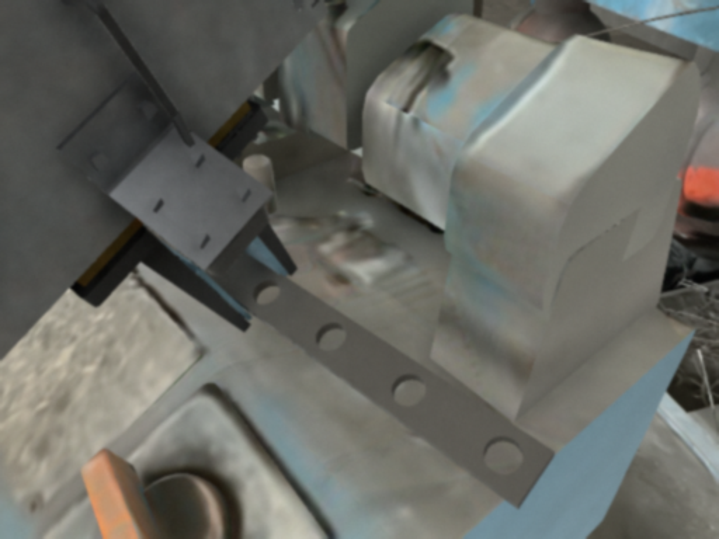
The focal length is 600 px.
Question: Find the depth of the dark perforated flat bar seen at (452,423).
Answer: about 18.5 centimetres

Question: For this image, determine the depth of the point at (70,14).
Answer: about 13.4 centimetres

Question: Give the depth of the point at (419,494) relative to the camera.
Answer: about 20.5 centimetres

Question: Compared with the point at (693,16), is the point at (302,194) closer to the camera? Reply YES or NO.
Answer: YES

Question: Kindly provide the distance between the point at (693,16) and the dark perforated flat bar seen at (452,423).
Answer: about 112.3 centimetres

